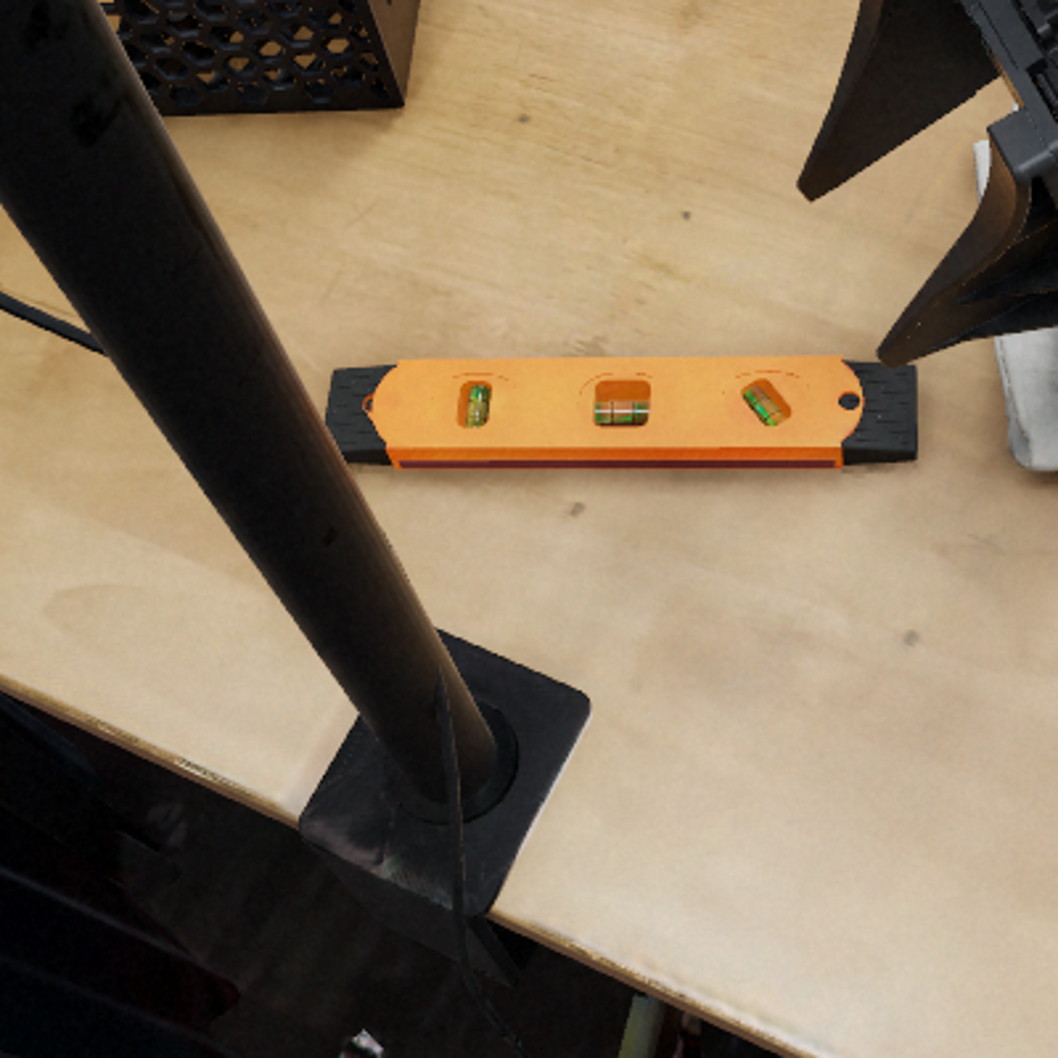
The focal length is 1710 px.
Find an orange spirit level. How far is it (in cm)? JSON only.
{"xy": [548, 416], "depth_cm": 66.4}
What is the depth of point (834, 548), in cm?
64.5
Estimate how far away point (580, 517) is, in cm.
66.3
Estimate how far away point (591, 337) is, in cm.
70.0
